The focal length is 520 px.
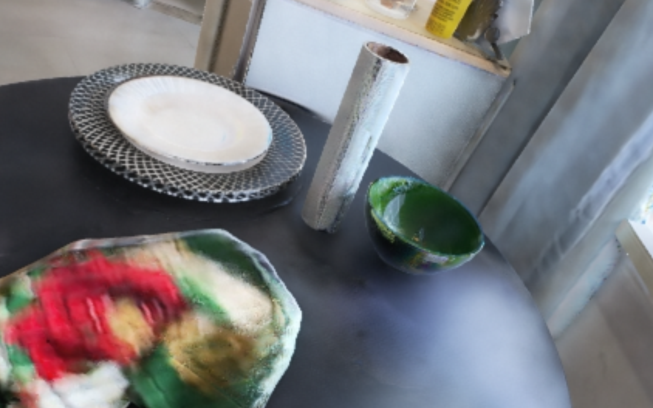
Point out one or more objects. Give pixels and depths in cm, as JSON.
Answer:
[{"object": "white small plate", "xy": [197, 138], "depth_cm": 61.0}, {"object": "green bowl", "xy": [430, 215], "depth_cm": 62.1}, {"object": "grey cylinder", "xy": [373, 112], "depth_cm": 49.9}]

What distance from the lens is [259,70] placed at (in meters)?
0.77

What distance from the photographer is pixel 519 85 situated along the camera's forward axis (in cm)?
76.7

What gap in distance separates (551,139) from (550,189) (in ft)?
0.20

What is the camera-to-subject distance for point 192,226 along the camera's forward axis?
522mm

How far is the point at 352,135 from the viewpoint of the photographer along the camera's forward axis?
1.690 feet

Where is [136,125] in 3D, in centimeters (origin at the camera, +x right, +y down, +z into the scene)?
(-20.6, -8.4, 56.6)

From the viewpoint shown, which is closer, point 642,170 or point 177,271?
point 177,271

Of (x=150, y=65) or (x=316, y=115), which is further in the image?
(x=316, y=115)

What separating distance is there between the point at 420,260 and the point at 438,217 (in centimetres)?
11.5

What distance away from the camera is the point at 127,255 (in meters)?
0.45

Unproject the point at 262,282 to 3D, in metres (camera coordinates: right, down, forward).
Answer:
(-0.060, 0.073, 0.486)

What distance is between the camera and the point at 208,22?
130.8cm

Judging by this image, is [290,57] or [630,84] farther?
[290,57]

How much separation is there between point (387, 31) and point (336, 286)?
386mm

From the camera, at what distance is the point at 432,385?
464 mm

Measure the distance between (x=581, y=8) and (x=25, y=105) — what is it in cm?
69.2

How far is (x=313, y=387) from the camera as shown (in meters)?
0.42
